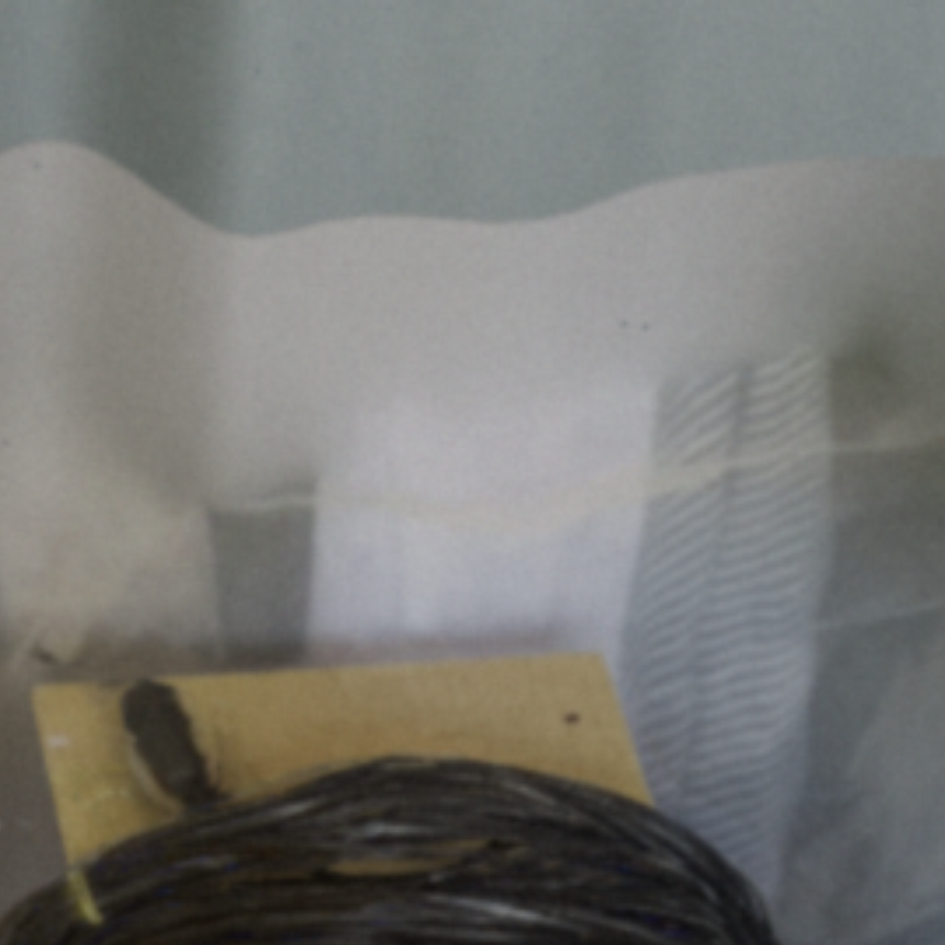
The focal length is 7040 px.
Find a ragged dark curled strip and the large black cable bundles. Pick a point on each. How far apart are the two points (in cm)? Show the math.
Ragged dark curled strip: at (169, 768), depth ≈ 477.4 cm
Large black cable bundles: at (677, 901), depth ≈ 466.5 cm
Offset across the image ≈ 35.7 cm
Depth offset = 477.4 − 466.5 = 10.9 cm
Total distance = √(offset across the image² + depth offset²) = √(35.7² + 10.9²) = 37.3 cm
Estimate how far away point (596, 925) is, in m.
4.644
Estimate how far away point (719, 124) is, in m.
4.869
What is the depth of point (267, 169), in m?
4.748
